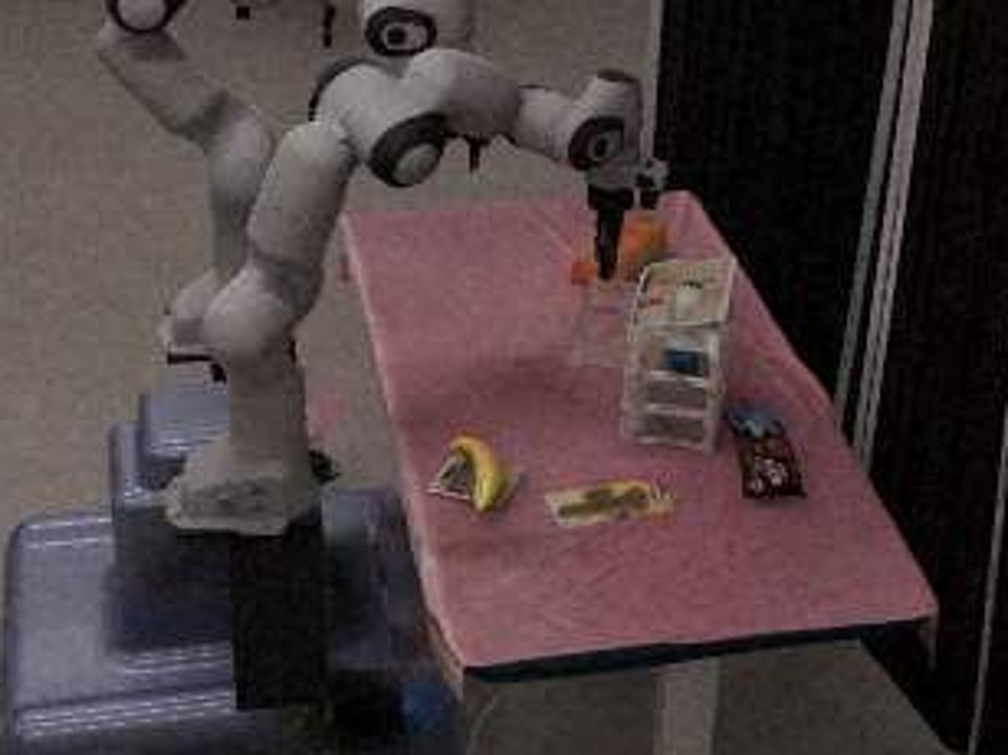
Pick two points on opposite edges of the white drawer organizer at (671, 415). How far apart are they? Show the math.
Real size ≈ 30.4 cm
Edge pixels: (639, 442), (656, 262)
Size in pixels = √((656 - 639)² + (442 - 262)²) = 181 px
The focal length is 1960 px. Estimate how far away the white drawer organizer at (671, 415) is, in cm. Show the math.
Depth = focal length · real size / size in pixels = 1960 · 30.4 / 181 = 329.2 cm
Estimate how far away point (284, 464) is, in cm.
285.6
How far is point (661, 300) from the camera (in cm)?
311.0
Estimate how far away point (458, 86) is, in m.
2.667
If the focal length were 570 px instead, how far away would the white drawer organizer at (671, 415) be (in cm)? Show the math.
Depth = focal length · real size / size in pixels = 570 · 30.4 / 181 = 95.7 cm
